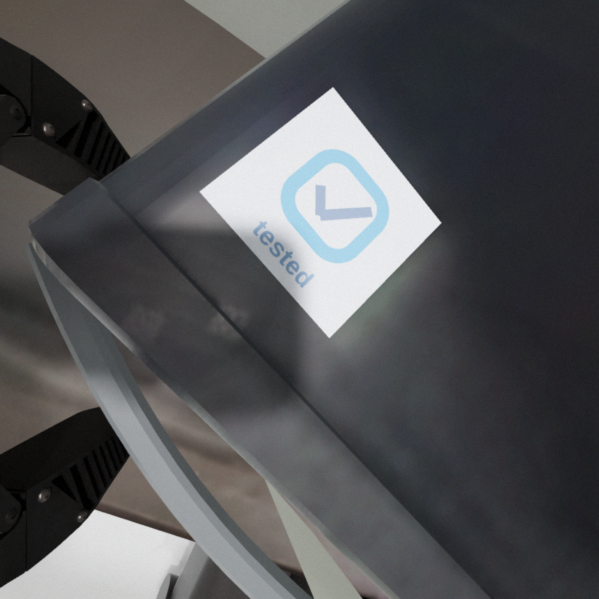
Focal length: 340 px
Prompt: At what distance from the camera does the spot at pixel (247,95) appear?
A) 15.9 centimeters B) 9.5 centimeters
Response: B) 9.5 centimeters

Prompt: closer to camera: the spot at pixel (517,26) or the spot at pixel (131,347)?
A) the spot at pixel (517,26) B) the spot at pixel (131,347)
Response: B) the spot at pixel (131,347)

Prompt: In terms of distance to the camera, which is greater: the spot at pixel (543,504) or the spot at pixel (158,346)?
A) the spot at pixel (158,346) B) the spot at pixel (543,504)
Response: B) the spot at pixel (543,504)

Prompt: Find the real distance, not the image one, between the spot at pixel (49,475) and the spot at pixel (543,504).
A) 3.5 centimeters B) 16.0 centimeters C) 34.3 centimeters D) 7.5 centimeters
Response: B) 16.0 centimeters

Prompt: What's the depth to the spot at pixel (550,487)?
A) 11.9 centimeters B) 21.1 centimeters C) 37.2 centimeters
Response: A) 11.9 centimeters

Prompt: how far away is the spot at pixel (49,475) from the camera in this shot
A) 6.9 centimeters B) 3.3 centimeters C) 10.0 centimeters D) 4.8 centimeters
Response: C) 10.0 centimeters

